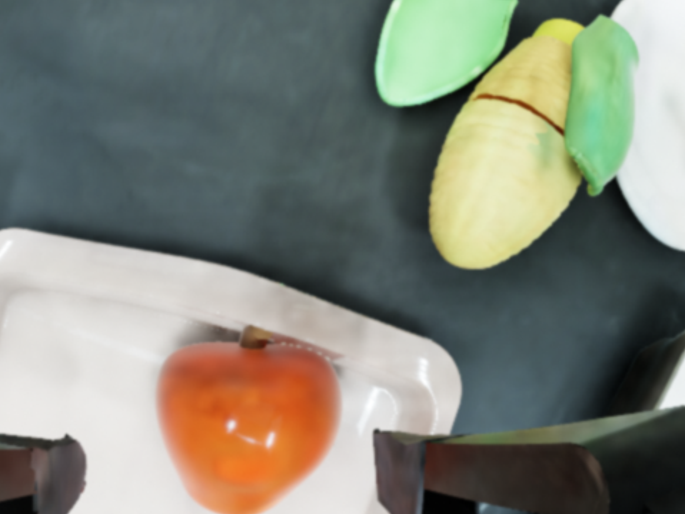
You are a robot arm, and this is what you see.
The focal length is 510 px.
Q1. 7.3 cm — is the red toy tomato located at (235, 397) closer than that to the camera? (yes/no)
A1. no

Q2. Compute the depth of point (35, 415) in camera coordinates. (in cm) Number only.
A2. 13.2

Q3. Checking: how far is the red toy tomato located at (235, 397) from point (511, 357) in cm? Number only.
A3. 9.3

